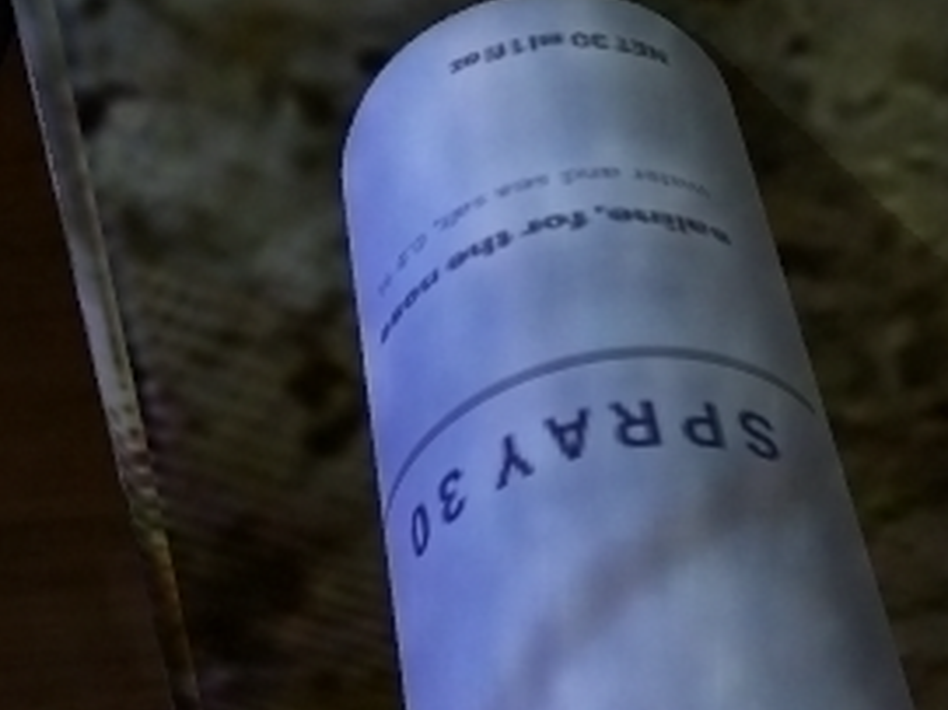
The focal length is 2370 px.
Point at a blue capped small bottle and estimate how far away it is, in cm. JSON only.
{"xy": [564, 596], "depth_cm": 16.1}
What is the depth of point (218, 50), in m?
0.212
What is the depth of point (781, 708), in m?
0.153
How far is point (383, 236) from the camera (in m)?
0.198
